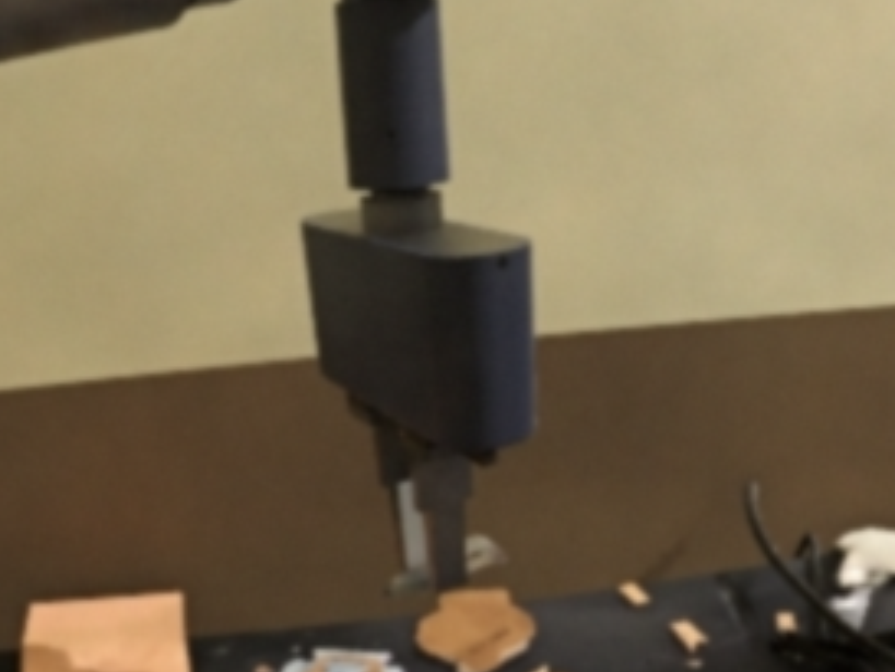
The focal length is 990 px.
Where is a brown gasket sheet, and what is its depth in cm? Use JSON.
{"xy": [470, 631], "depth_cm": 61.7}
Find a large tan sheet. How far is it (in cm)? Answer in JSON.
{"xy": [93, 660], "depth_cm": 58.8}
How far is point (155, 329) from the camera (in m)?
0.643
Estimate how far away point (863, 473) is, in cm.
77.9
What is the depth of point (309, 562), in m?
0.718
